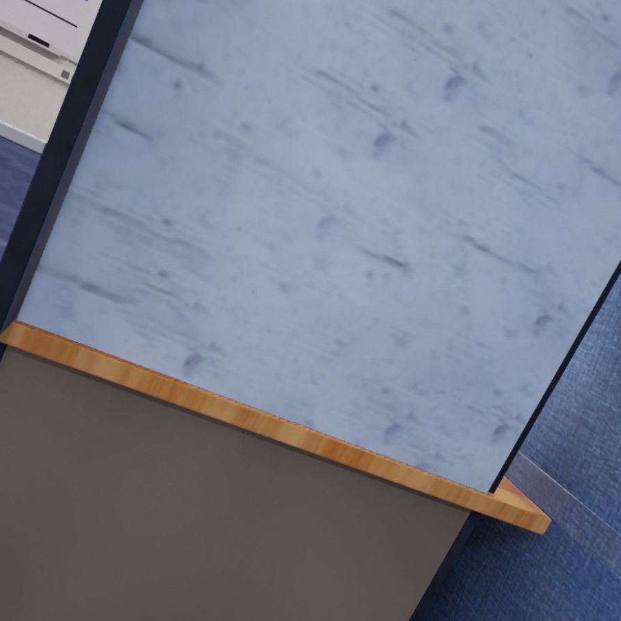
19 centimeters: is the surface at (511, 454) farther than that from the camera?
Yes.
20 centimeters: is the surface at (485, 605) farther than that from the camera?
Yes.
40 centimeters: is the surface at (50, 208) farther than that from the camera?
No.
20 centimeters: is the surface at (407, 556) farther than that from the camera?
Yes.
